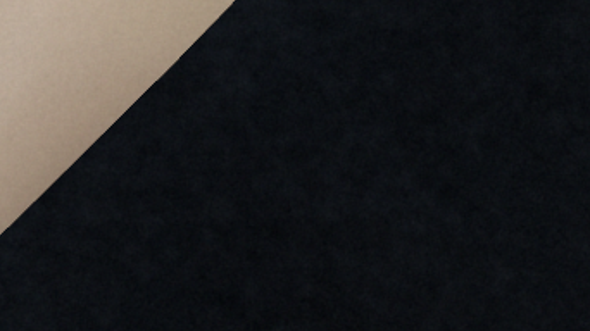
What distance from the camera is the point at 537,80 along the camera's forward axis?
26.7 centimetres

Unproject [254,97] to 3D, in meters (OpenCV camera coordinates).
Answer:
(-0.010, -0.016, 0.278)

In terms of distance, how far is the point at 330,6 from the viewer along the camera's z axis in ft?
0.90

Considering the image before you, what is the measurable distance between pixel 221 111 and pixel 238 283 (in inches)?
1.62

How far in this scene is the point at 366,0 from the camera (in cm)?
27.3

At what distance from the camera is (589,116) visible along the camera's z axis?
10.46 inches

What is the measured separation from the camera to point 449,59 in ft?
0.89

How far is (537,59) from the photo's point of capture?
26.7 cm

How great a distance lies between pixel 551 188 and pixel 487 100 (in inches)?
1.00

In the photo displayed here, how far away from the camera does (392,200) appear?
0.894 feet

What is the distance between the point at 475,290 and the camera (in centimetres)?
26.9

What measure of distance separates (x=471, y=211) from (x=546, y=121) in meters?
0.03

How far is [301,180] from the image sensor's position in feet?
0.91

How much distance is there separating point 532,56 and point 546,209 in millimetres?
36

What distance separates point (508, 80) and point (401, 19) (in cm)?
2.9

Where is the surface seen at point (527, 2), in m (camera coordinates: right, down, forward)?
(0.054, -0.038, 0.267)

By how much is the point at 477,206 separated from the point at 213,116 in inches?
2.61

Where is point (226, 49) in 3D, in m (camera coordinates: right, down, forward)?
(-0.016, -0.028, 0.279)
